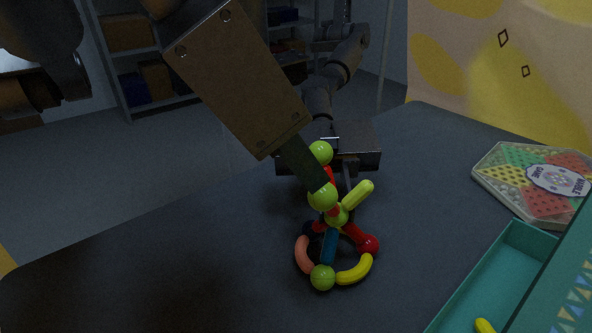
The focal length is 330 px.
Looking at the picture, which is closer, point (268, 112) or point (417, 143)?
point (268, 112)

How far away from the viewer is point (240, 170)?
93.0 cm

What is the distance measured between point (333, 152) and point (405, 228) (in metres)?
0.189

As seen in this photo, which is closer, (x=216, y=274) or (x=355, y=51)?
(x=216, y=274)

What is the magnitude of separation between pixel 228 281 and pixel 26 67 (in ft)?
1.127

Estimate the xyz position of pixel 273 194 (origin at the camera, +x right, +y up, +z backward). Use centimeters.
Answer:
(-4.3, -5.3, -61.7)

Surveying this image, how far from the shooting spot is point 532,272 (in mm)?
460

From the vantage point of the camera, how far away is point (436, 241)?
1.680ft

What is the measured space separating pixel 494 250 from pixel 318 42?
0.658m

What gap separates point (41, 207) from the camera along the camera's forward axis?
67.94 inches

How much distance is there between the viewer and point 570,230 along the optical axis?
0.278 m

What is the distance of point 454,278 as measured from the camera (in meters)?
0.457

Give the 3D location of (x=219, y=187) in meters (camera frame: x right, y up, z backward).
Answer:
(-0.150, -0.041, -0.638)

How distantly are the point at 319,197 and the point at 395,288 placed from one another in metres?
0.200

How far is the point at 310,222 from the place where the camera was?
0.505m

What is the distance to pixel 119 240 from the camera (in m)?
0.528

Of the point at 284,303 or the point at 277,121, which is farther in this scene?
the point at 284,303
